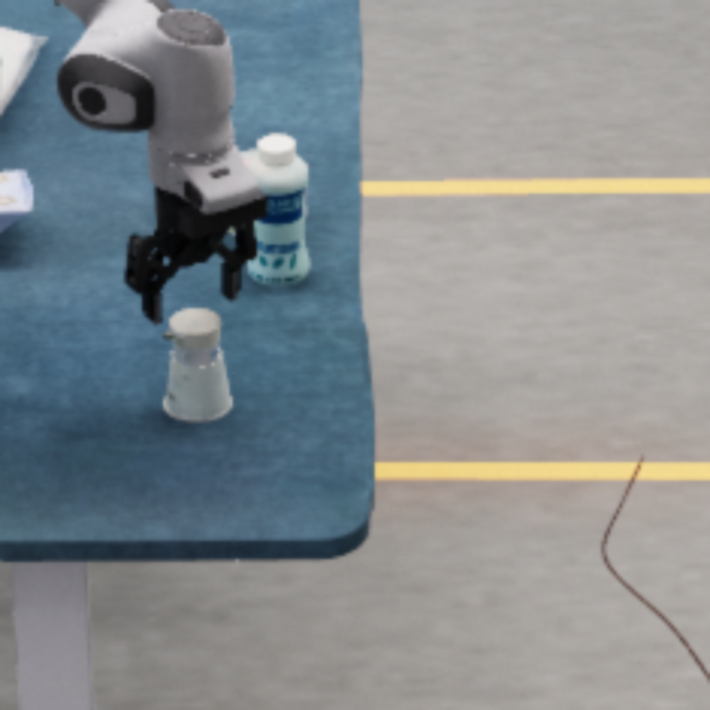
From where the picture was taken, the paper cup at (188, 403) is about 4.53m away.
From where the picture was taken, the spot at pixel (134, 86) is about 4.31m away.
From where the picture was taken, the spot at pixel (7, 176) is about 4.85m away.
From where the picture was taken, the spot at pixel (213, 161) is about 4.36m away.
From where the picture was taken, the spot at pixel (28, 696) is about 4.63m away.
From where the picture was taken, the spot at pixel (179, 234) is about 4.42m away.
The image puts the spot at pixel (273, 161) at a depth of 4.70m.
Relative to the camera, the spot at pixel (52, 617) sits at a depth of 4.57m.
